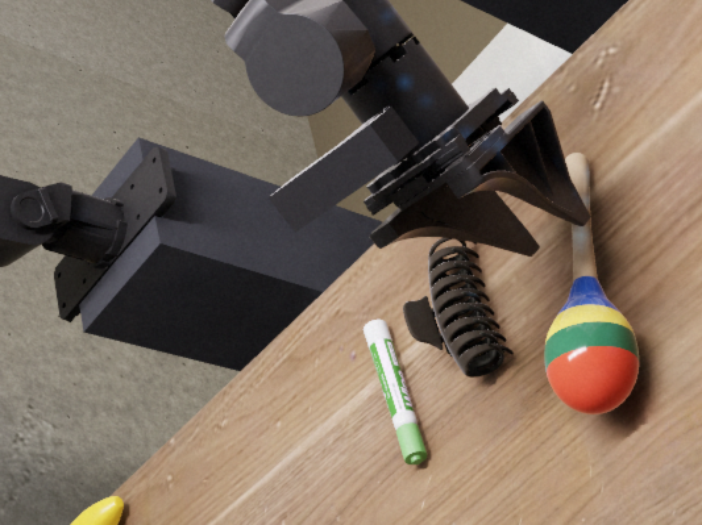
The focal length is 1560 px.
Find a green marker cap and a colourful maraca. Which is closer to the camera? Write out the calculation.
Green marker cap: at (414, 438), depth ~ 108.4 cm
Colourful maraca: at (595, 345), depth ~ 92.5 cm
Comparison: 92.5 < 108.4
Closer to the camera: colourful maraca
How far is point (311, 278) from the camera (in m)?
1.571
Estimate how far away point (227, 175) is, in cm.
159.1
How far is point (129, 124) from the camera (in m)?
2.523
